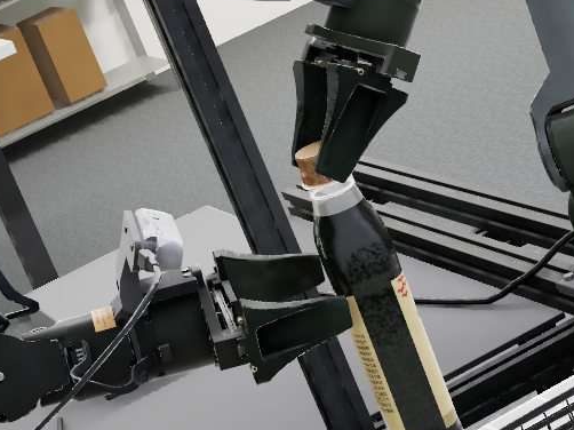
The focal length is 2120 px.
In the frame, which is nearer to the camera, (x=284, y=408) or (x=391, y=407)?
(x=391, y=407)

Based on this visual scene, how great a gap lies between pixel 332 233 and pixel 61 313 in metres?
0.787

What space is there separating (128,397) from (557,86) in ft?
1.950

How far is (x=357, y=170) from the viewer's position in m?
2.402

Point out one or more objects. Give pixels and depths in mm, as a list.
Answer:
- tall dark seasoning bottle (340, 219): 1410 mm

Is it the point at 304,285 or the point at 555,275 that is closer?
the point at 304,285

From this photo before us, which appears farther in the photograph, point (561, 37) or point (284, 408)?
point (284, 408)

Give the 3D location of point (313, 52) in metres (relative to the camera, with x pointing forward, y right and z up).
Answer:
(1.473, 0.019, 0.113)

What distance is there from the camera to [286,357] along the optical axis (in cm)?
138.1

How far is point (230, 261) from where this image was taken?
4.868 feet

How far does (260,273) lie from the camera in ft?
4.888

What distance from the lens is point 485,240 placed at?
1984mm

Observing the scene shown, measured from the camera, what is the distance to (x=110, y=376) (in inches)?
55.49

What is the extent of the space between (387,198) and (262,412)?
1.777ft

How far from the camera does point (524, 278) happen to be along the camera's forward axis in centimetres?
184.3

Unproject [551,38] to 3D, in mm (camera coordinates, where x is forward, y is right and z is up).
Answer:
(1665, 208, 139)

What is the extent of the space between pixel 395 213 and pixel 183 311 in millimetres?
797

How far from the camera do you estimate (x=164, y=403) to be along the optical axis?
1.985 metres
